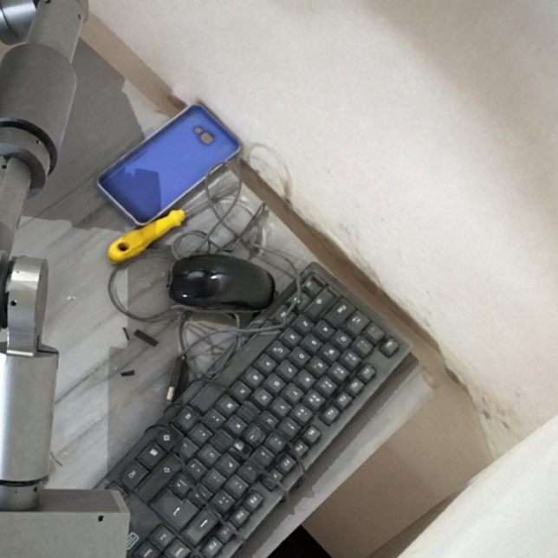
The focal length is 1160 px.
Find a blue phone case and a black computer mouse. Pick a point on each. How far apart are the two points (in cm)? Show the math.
Blue phone case: at (147, 174), depth ≈ 116.4 cm
Black computer mouse: at (245, 290), depth ≈ 109.5 cm
Difference in the image plane ≈ 15.4 cm
Depth difference = 116.4 − 109.5 = 6.9 cm
Straight-line distance = √(difference in the image plane² + depth difference²) = √(15.4² + 6.9²) = 16.9 cm
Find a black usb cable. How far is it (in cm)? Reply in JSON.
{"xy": [175, 371], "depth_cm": 107.7}
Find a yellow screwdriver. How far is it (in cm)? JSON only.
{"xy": [144, 237], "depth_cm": 112.4}
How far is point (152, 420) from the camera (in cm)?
107.2
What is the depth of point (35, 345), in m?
0.72
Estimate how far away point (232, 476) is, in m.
1.04
